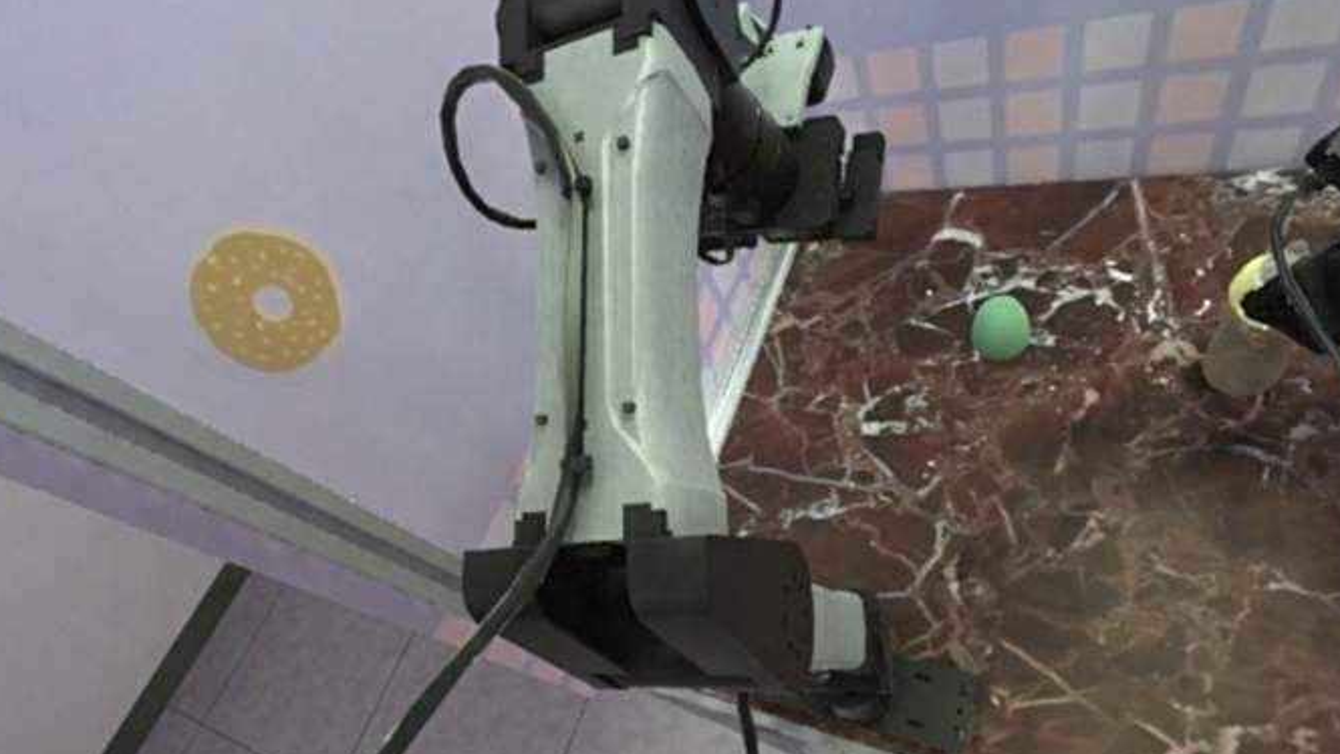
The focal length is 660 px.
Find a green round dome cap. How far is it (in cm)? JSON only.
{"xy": [990, 329], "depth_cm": 70.3}
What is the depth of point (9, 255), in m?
0.321
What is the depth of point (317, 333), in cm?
45.3
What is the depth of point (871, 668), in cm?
48.6
